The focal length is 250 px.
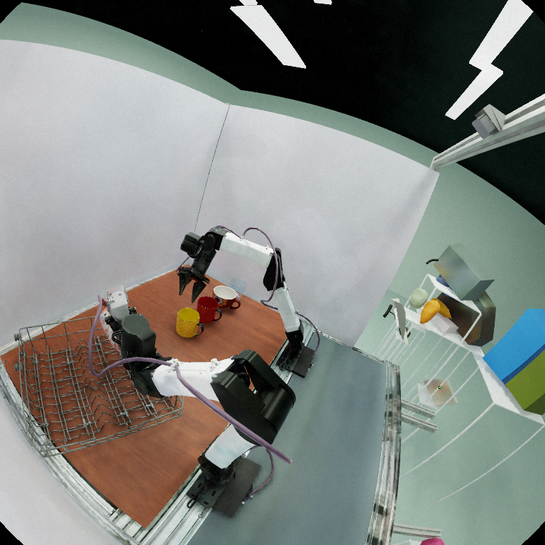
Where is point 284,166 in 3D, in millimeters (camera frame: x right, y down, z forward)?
(58, -494, 1114)

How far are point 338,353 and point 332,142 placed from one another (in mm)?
974

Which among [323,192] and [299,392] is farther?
[323,192]

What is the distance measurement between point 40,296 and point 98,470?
623mm

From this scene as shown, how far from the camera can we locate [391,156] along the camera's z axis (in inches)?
36.38

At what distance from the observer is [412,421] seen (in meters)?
0.855

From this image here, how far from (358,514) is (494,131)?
1.002m

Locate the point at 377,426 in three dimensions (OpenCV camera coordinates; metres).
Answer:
(0.405, 0.594, 0.796)

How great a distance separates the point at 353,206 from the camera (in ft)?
3.449

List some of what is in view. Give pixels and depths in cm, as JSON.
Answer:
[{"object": "grey wire dish rack", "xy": [16, 336], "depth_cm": 47.8}, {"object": "red cup", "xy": [211, 309], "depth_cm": 100.2}, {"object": "yellow cup", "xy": [192, 316], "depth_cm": 97.1}]

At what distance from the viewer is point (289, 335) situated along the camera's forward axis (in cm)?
96.4

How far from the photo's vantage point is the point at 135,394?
2.075 ft

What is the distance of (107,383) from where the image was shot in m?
0.617

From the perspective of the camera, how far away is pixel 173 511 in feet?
1.243

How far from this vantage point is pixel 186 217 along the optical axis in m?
1.295

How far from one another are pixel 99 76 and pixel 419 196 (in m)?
1.265

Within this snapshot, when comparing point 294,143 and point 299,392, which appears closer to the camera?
point 299,392

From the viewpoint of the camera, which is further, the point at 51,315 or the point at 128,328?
the point at 51,315
